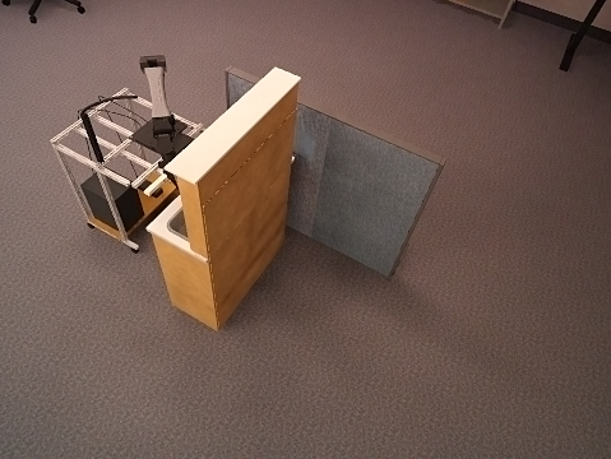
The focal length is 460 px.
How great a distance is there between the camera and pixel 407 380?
216.0cm

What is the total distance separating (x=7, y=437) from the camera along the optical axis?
1868mm

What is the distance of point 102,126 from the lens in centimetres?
297.3

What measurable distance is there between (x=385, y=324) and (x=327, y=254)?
49.8cm

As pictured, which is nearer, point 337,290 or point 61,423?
point 61,423

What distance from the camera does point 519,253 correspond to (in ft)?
8.771

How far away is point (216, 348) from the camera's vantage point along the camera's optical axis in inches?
85.29

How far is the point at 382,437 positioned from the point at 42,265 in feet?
6.061

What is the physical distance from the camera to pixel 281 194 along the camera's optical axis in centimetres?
212.2

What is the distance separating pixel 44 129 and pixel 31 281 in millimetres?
1130

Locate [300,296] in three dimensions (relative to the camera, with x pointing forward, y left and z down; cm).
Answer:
(237.1, 2.6, 34.5)

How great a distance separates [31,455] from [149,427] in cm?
45.2

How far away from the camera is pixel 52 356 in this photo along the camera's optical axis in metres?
2.077

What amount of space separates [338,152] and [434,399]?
1.215 metres

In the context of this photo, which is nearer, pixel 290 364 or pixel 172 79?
pixel 290 364

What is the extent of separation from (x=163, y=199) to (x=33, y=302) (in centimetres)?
80.7

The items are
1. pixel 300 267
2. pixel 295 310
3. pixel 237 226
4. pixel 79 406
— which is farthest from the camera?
pixel 300 267

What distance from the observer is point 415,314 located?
7.779ft

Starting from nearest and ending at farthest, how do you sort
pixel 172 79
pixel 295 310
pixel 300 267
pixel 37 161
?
1. pixel 295 310
2. pixel 300 267
3. pixel 37 161
4. pixel 172 79

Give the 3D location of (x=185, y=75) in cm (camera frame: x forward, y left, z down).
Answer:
(337.0, 88.4, -113.4)

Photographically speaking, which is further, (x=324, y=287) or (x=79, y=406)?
(x=324, y=287)

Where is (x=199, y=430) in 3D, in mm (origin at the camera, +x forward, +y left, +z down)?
(1950, 447, 848)

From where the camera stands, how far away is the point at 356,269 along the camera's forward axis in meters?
2.501
